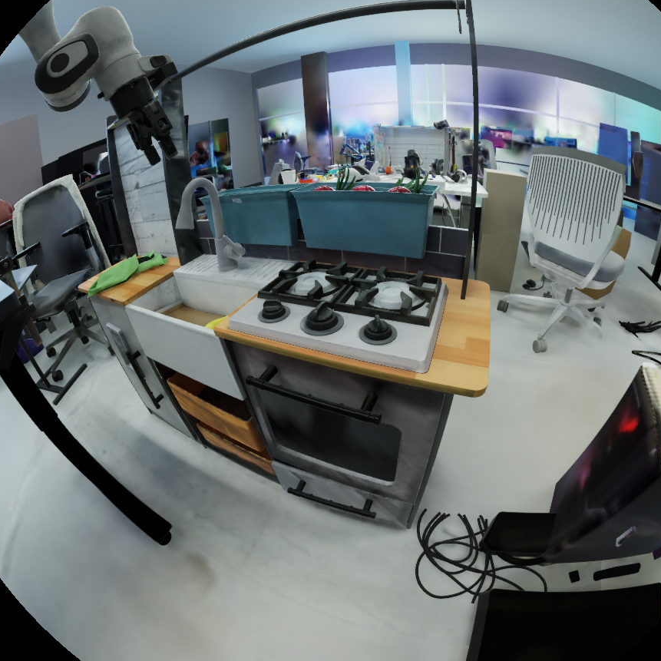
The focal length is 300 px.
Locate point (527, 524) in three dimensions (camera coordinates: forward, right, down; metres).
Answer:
(0.520, 0.472, 0.490)

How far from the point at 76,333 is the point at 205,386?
128.4 centimetres

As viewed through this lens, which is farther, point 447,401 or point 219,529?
point 219,529

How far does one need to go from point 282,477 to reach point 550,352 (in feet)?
4.02

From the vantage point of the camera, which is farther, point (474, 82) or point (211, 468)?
point (211, 468)

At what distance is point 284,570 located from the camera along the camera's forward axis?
1.900ft

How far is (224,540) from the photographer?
64.6 centimetres

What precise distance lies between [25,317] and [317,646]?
0.90 meters

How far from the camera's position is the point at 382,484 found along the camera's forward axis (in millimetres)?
527

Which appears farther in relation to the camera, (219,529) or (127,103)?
(219,529)

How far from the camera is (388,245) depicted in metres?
0.51

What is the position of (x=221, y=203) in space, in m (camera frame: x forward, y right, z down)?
(0.605, -0.249, -0.283)

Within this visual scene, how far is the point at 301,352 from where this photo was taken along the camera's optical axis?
1.256 feet

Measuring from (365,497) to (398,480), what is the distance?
13.5 cm

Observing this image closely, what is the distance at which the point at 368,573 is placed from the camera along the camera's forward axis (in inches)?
21.93

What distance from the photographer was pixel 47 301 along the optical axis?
3.449 feet

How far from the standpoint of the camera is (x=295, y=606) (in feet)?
1.62
